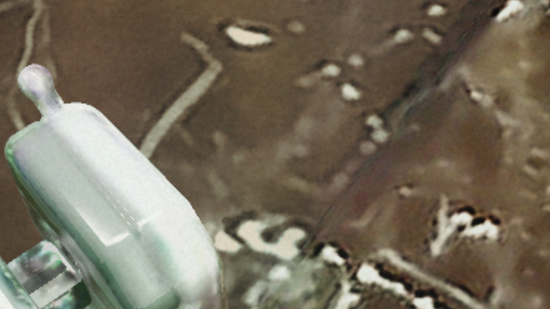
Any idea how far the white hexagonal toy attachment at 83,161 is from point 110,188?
0.007 m

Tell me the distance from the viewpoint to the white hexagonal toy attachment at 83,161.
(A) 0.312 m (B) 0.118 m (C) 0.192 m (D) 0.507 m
C

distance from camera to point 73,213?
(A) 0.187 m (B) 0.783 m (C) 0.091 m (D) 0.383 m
A

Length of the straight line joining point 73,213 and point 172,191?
0.017 m

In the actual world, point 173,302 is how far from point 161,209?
0.016 m

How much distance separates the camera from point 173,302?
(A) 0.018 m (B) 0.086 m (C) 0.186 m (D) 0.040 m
C

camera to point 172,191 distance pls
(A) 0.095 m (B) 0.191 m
B

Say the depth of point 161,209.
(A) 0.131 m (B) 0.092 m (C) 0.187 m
C

